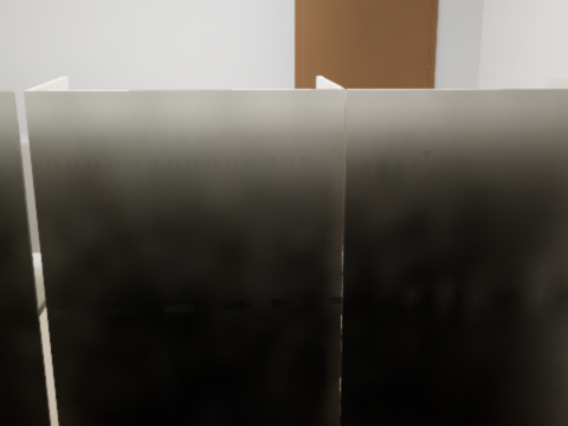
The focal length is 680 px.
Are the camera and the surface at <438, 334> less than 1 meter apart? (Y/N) N.
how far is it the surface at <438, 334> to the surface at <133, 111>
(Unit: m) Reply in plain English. Straight-line distance, the surface at <438, 334> to the surface at <133, 111>: 1.12 meters.
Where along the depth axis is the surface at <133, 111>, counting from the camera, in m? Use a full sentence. The distance from the camera to the surface at <133, 111> is 1.85 meters.
